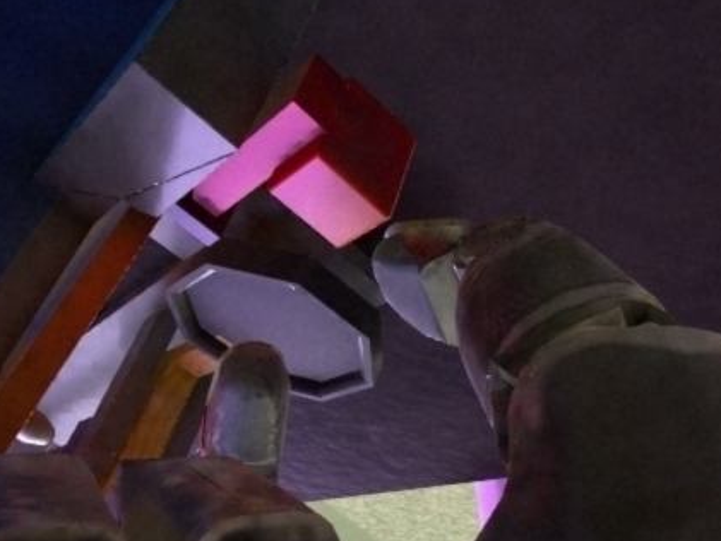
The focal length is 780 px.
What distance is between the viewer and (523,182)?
0.250 metres

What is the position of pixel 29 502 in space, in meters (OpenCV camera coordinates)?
(-0.027, 0.019, 0.063)

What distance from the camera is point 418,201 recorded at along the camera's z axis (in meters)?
0.268

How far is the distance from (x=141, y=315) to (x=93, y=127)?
7.89 inches

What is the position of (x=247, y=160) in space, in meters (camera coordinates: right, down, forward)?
(-0.023, -0.022, 0.163)

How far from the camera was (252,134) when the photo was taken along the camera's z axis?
0.158 m

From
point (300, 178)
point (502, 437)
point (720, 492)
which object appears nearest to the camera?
point (720, 492)

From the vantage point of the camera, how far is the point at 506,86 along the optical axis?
0.744 feet

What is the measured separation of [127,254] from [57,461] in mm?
96

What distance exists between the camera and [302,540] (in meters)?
0.070

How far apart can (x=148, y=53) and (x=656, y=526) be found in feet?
0.415

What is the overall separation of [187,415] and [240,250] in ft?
0.345

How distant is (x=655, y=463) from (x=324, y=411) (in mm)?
343

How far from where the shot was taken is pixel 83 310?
160mm

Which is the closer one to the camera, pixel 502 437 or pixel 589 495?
pixel 589 495

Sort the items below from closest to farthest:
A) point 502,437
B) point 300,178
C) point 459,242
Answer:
point 502,437, point 459,242, point 300,178

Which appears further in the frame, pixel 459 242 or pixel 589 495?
pixel 459 242

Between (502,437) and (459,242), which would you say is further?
(459,242)

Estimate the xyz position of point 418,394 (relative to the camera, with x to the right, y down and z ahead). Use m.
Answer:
(0.027, 0.058, 0.357)

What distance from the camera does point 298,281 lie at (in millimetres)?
246

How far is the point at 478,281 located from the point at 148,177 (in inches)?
3.61

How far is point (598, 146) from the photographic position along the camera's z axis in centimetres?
23.3

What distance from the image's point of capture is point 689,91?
21.3 cm
